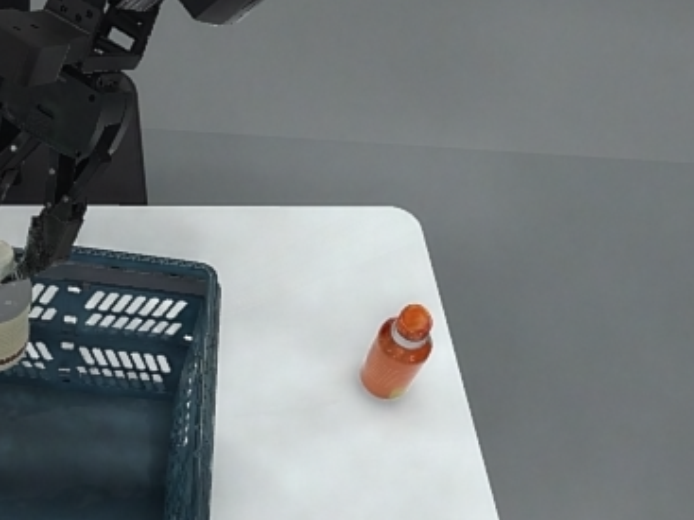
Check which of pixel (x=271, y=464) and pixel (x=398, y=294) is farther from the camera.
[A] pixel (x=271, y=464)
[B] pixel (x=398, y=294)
B
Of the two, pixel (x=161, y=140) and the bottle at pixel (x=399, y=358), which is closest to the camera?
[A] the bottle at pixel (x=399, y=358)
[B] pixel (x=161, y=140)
A
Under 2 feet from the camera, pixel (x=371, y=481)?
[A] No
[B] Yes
A
